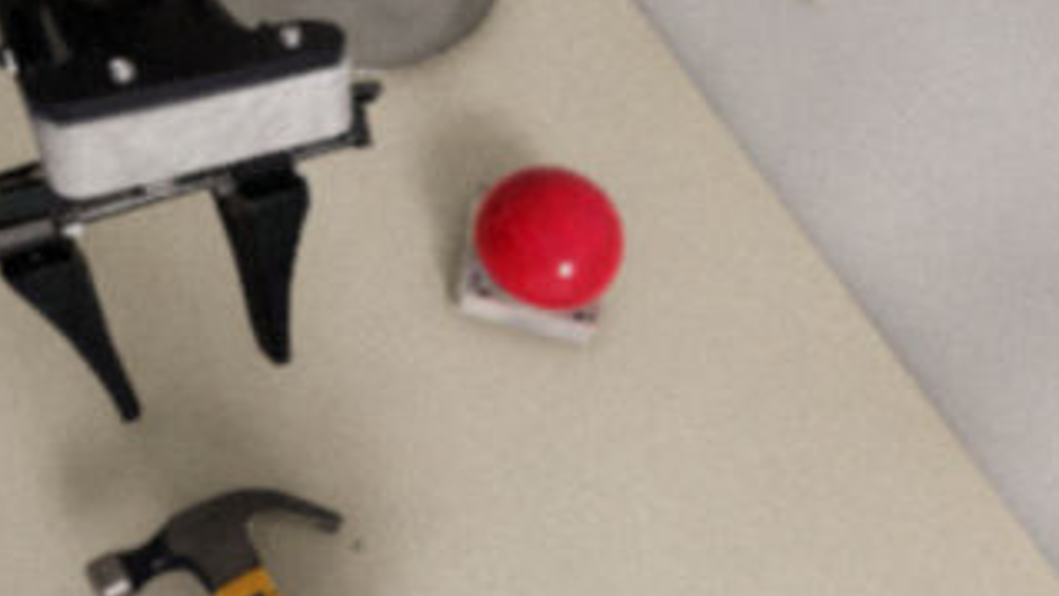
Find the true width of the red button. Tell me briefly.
3.4 inches, roughly.
